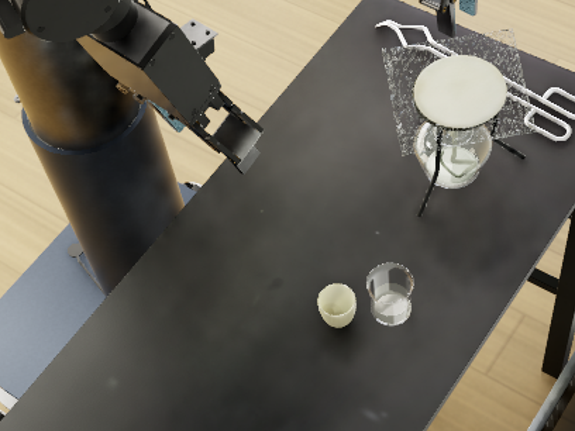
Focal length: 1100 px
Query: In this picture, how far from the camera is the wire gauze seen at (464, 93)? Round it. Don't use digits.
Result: one hundred twenty-four centimetres
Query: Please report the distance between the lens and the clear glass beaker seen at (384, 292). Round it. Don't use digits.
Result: one hundred twenty-five centimetres
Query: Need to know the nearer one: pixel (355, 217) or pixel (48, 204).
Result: pixel (355, 217)
